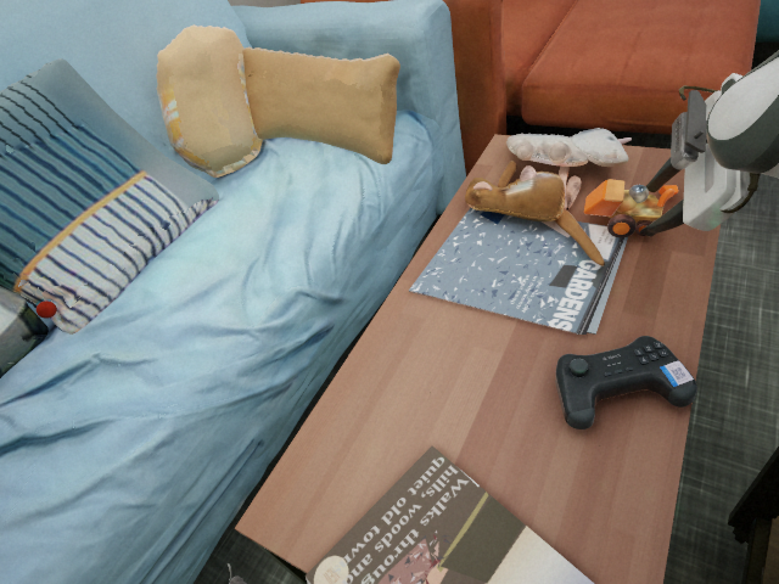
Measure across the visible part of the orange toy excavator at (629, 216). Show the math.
Physical size ≈ 8.0 cm
Edge pixels: (627, 237), (632, 186)
Size in pixels = sqrt((632 - 627)^2 + (237 - 186)^2) = 51 px
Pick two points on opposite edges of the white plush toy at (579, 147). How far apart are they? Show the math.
Physical size ≈ 20.5 cm
Edge pixels: (507, 147), (621, 147)
Size in pixels = 621 - 507 = 114 px
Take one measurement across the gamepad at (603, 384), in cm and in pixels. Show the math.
Physical size ≈ 15.2 cm
Edge pixels: (558, 394), (685, 366)
Size in pixels = sqrt((685 - 558)^2 + (394 - 366)^2) = 130 px
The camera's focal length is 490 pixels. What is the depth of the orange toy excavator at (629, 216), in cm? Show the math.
Distance = focal length * physical size / size in pixels = 490 * 8.0 / 51 = 76.9 cm
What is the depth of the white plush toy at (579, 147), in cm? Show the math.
Distance = focal length * physical size / size in pixels = 490 * 20.5 / 114 = 88.1 cm
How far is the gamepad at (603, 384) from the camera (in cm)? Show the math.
Distance = focal length * physical size / size in pixels = 490 * 15.2 / 130 = 57.3 cm
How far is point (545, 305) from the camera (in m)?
0.736
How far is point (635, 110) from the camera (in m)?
1.269
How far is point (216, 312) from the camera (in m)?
0.932
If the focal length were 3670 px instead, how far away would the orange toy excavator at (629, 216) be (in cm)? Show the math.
Distance = focal length * physical size / size in pixels = 3670 * 8.0 / 51 = 575.7 cm
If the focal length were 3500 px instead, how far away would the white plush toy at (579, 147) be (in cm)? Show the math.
Distance = focal length * physical size / size in pixels = 3500 * 20.5 / 114 = 629.4 cm
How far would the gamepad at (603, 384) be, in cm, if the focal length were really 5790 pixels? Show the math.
Distance = focal length * physical size / size in pixels = 5790 * 15.2 / 130 = 677.0 cm
